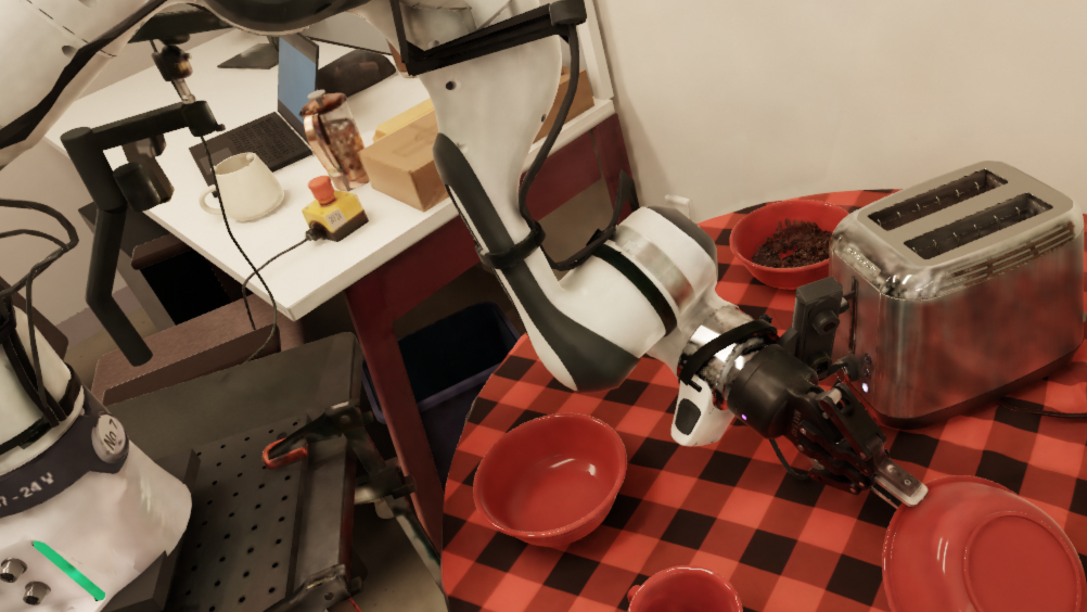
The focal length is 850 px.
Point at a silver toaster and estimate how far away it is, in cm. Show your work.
Pixel: (941, 344)
Endpoints: (916, 184), (999, 399)
Apparent span = sqrt((999 - 916)**2 + (399 - 184)**2) = 230 px
True span ~ 23.0 cm
Distance = focal length * true span / apparent span = 850 * 23.0 / 230 = 85.0 cm
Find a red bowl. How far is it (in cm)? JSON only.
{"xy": [1023, 572], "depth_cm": 61.4}
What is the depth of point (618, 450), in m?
0.86
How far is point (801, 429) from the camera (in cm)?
71.0
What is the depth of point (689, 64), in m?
1.54
